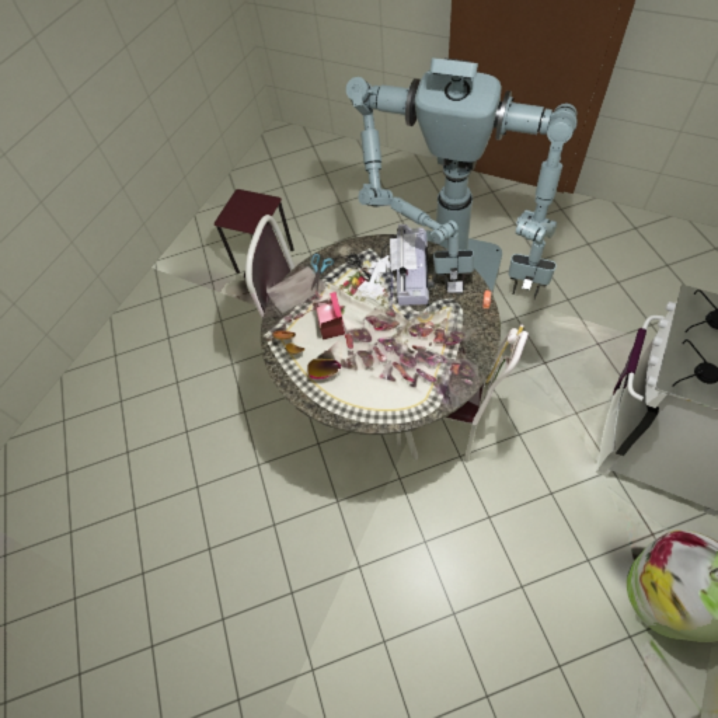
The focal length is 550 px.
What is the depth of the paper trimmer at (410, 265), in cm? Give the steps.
Physical size ≈ 13.1 cm
Edge pixels: (397, 265), (427, 265)
Size in pixels = 427 − 397 = 30 px
Distance from the camera = focal length × physical size / size in pixels = 550 × 13.1 / 30 = 240.2 cm
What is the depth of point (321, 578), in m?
2.546
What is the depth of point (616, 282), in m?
3.251
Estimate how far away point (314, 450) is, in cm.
287.3
